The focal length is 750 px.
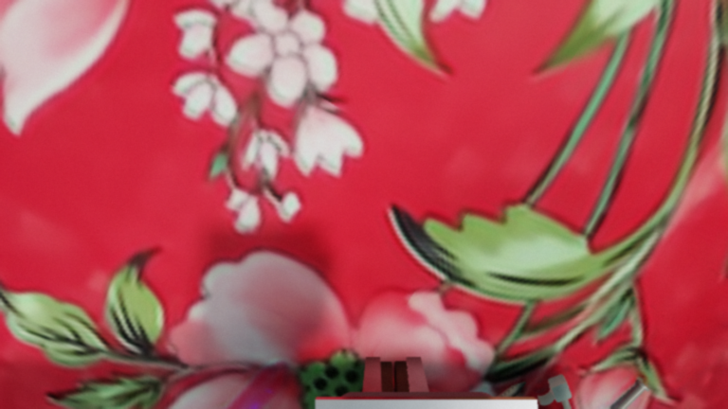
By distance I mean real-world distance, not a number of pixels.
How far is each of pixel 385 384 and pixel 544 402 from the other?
44 mm

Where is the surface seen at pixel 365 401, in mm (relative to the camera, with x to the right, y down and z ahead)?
(0, 24, 91)

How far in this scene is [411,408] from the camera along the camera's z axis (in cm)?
9.1

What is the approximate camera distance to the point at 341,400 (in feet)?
0.298

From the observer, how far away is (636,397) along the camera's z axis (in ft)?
0.641

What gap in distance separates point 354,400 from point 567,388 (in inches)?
4.59

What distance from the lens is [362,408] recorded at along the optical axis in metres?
0.091

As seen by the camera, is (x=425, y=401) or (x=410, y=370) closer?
(x=425, y=401)

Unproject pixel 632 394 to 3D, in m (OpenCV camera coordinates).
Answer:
(0.070, 0.050, 0.196)

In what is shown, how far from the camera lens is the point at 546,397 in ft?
0.641

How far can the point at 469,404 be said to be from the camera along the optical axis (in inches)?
3.57

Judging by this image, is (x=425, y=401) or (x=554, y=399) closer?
(x=425, y=401)

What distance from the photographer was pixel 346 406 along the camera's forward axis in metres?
0.091

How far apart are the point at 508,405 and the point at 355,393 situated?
2.5cm

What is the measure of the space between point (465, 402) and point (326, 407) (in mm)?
17

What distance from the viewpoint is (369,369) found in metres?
0.188

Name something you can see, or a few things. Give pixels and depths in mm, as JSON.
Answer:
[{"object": "small grey fastener", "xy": [563, 396], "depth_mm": 193}]

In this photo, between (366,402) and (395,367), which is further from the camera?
(395,367)
